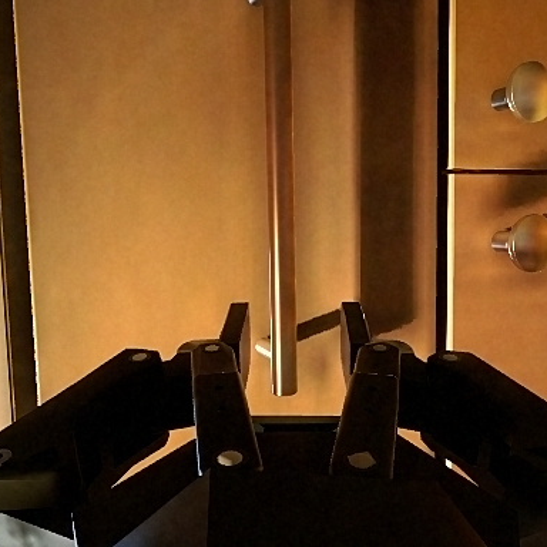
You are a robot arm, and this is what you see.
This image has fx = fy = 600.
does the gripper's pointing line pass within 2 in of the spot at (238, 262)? yes
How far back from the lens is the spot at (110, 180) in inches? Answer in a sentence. From where the picture was taken, the spot at (110, 180) is about 9.8 in away.
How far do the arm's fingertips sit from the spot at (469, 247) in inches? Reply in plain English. Straight-line range from the fingertips to the spot at (469, 247): 5.8 in.
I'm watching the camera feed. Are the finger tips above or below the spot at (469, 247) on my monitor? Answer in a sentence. The finger tips appear below the spot at (469, 247) in the picture.
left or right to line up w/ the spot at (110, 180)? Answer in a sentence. Compared with the jaws, the spot at (110, 180) is off to the left.
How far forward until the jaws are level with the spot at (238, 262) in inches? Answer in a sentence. The gripper's remaining advance to be level with the spot at (238, 262) is 2.5 in.
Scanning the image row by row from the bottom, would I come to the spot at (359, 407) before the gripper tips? Yes.
